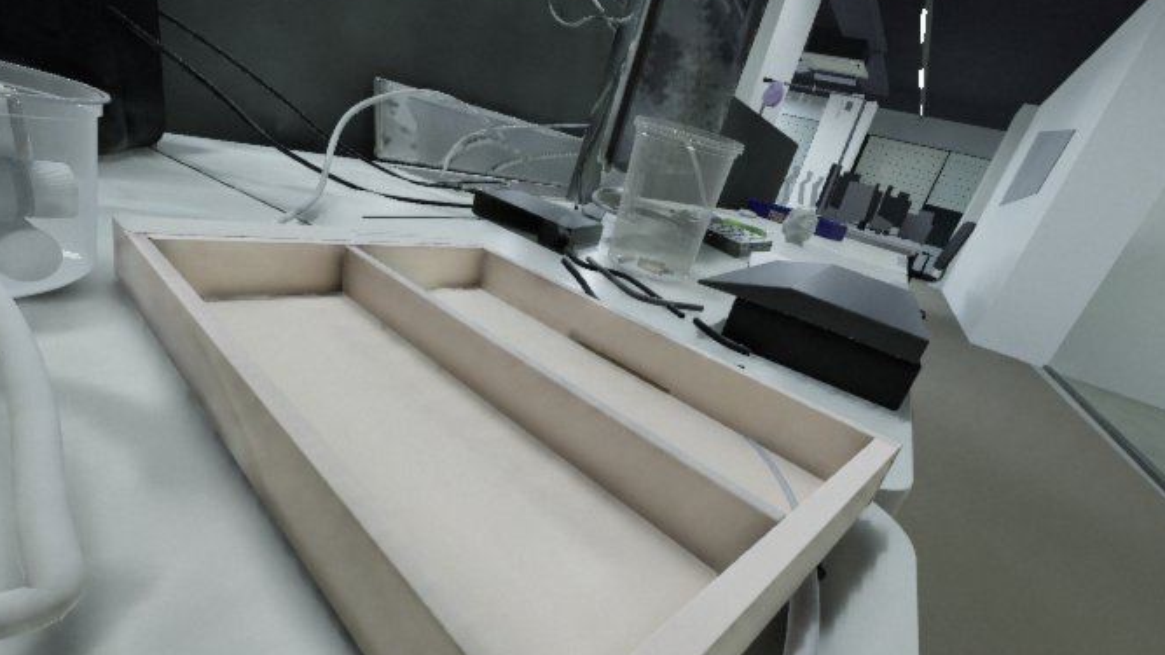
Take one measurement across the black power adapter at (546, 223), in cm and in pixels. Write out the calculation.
Actual size ≈ 14.7 cm
Endpoints: (476, 189), (593, 246)
Apparent size = √((593 − 476)² + (246 − 189)²) = 130 px
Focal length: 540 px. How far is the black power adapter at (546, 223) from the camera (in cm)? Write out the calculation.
Depth = focal length × actual size ÷ apparent size = 540 × 14.7 ÷ 130 = 61.1 cm
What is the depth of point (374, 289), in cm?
25.8
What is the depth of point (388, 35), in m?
0.775
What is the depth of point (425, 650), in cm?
9.0
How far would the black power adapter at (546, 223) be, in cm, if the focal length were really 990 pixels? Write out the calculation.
Depth = focal length × actual size ÷ apparent size = 990 × 14.7 ÷ 130 = 111.9 cm
